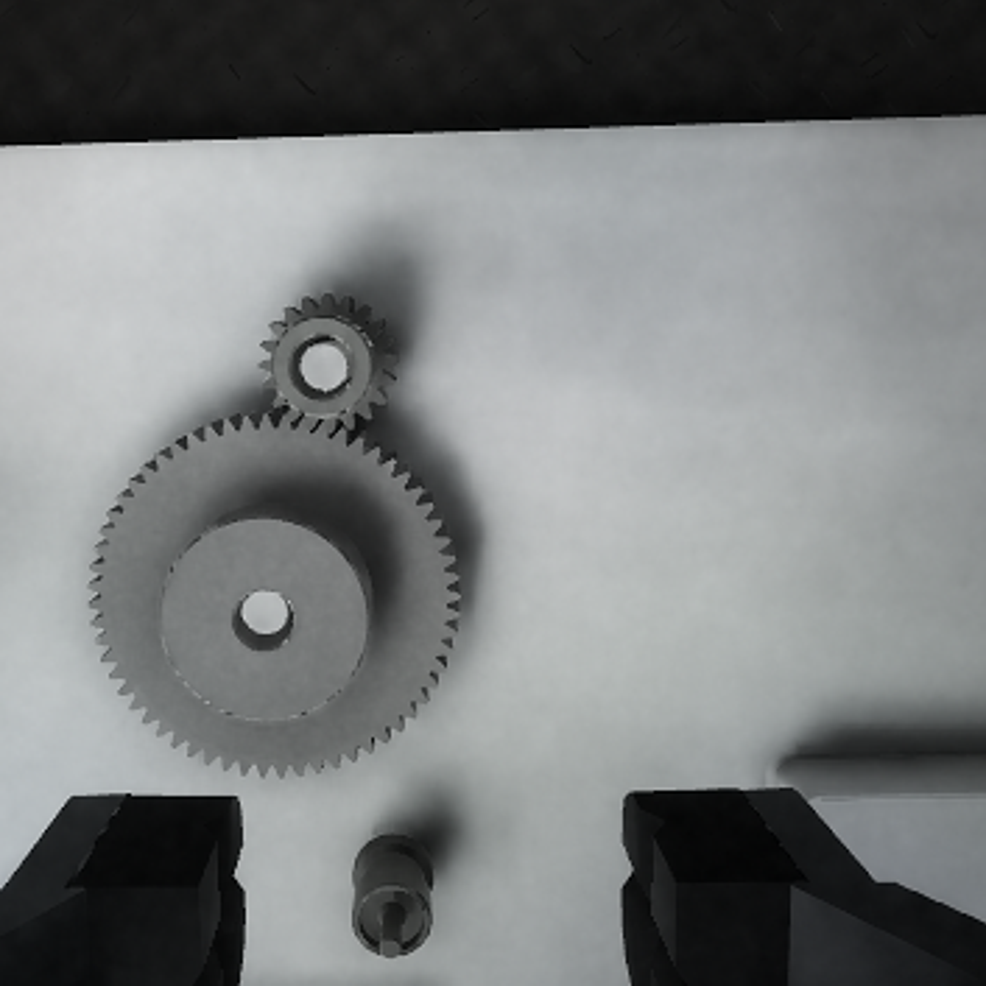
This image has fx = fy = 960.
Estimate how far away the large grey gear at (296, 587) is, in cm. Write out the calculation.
Actual size ≈ 6.2 cm
Edge pixels: (97, 645), (451, 543)
Apparent size = sqrt((451 - 97)^2 + (645 - 543)^2) = 368 px
Depth = focal length * actual size / apparent size = 960 * 6.2 / 368 = 16.2 cm
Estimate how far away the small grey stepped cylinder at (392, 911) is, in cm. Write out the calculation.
Actual size ≈ 2.2 cm
Edge pixels: (392, 833), (392, 957)
Apparent size = 957 - 833 = 124 px
Depth = focal length * actual size / apparent size = 960 * 2.2 / 124 = 17.0 cm
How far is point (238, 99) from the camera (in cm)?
16.8
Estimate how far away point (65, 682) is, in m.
0.173
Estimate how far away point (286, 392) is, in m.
0.146
